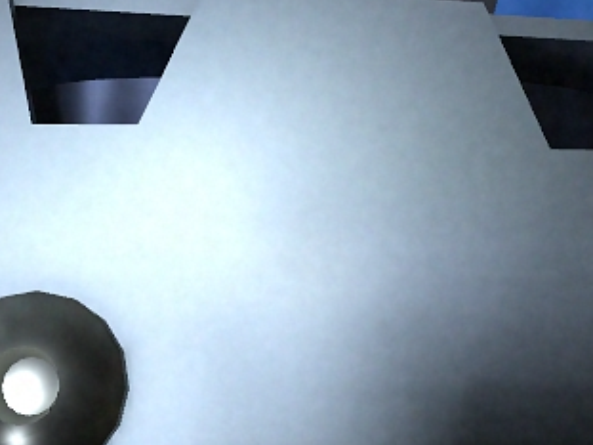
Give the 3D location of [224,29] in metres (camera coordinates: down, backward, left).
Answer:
(-0.009, -0.056, 0.003)

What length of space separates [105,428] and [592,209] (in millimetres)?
24

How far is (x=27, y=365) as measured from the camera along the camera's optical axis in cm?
5.4

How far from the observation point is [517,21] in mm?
56

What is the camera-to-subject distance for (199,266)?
0.180ft

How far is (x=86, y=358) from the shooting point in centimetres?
5.3

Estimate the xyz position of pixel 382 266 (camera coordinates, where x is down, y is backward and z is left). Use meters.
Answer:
(0.002, -0.054, -0.004)

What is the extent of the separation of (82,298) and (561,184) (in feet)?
0.073

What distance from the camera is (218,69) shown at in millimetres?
56

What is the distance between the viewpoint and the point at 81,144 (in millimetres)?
56

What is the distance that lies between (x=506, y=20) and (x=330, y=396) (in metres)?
0.019

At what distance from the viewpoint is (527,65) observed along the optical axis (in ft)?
0.200

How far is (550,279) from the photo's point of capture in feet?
0.175

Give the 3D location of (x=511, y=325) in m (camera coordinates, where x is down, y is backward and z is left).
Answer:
(0.005, -0.053, -0.010)

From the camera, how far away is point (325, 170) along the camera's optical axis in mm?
55

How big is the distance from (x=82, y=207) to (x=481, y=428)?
0.021 metres
